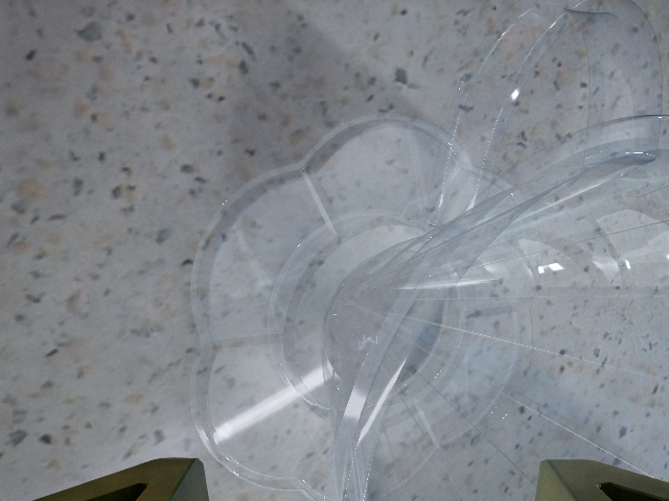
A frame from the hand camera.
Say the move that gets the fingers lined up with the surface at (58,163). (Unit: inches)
left by 2.3 and up by 0.6

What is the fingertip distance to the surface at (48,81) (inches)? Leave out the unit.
3.9

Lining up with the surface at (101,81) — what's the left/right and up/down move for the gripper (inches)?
left by 2.0 and up by 1.2

